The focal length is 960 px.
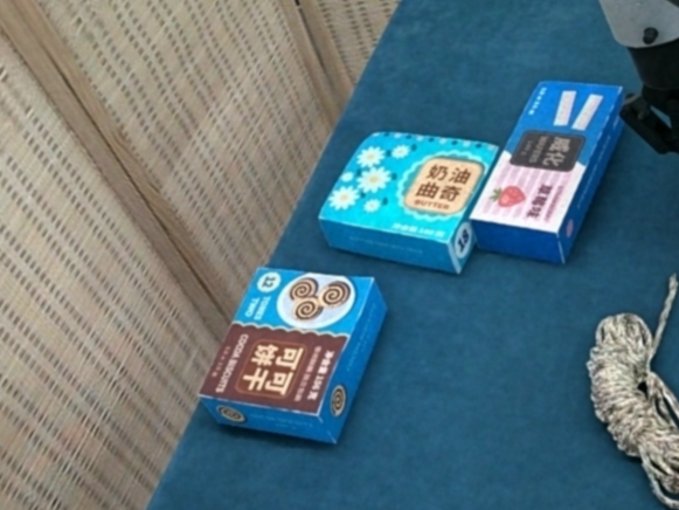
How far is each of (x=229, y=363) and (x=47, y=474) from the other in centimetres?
38.9

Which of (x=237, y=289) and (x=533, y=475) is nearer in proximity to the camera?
(x=533, y=475)

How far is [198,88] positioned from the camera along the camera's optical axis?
1404 mm

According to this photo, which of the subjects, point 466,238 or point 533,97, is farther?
point 533,97

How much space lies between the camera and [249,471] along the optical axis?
3.052ft

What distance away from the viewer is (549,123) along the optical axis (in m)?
1.038

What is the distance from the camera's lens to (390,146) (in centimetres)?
109.1

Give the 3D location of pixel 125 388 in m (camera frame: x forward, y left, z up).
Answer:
(1.320, 0.293, -0.183)

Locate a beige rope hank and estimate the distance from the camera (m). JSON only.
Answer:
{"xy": [667, 442], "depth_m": 0.793}

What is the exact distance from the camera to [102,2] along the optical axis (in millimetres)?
1205

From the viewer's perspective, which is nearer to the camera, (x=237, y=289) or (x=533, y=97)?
(x=533, y=97)

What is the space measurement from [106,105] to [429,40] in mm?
430

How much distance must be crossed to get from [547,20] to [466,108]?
6.90 inches

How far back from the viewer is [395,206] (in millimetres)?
1028

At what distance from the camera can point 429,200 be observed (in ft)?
3.338

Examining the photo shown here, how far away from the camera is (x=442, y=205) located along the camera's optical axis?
3.305 feet

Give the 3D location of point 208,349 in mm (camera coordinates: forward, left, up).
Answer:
(1492, 202, -145)

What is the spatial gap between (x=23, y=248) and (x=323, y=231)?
1.176 feet
